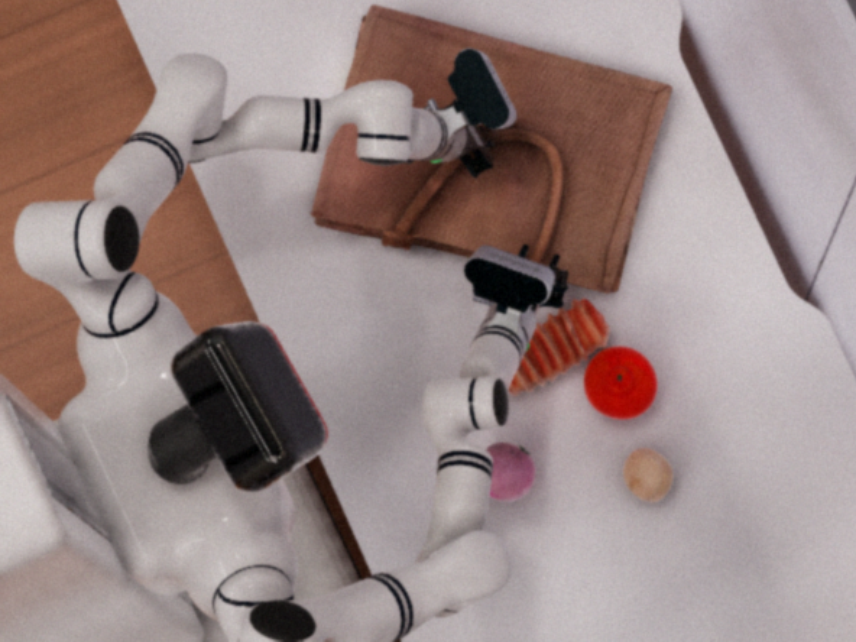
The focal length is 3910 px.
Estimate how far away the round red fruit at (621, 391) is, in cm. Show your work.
Real size ≈ 8.3 cm
Opposite edges: (621, 345), (621, 418)
Size in pixels = 418 - 345 = 73 px
Depth = focal length · real size / size in pixels = 3910 · 8.3 / 73 = 444.6 cm
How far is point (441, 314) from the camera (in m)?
4.54
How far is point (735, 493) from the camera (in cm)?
450.2
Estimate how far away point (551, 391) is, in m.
4.52
